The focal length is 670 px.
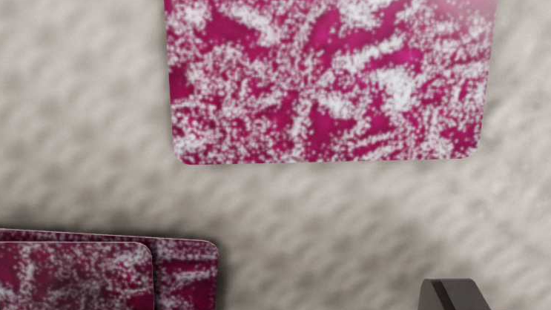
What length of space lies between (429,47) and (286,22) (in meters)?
0.025

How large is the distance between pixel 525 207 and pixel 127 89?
8.1 cm

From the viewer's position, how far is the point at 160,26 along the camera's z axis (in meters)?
0.118

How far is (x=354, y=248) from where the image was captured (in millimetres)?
139

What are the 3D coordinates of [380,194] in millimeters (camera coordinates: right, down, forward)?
(20, 8, 134)

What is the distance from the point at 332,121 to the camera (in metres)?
0.121

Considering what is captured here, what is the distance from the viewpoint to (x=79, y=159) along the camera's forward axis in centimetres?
12.7

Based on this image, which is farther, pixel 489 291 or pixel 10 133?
pixel 489 291

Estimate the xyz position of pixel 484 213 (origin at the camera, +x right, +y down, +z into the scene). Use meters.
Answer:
(0.042, 0.012, 0.137)

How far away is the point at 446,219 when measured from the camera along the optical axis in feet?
0.451

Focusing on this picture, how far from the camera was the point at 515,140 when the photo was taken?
131 mm

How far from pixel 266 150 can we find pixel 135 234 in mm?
33

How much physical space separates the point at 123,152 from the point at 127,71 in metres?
0.016

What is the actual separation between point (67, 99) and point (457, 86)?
7.0 centimetres

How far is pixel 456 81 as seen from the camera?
11.9 centimetres

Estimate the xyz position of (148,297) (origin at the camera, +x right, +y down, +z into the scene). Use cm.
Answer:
(-2.5, 2.8, 13.2)

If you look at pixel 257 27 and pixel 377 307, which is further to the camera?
pixel 377 307

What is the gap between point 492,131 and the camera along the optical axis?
13.0 centimetres

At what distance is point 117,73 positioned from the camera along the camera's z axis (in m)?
0.121

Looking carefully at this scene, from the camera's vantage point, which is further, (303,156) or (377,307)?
(377,307)
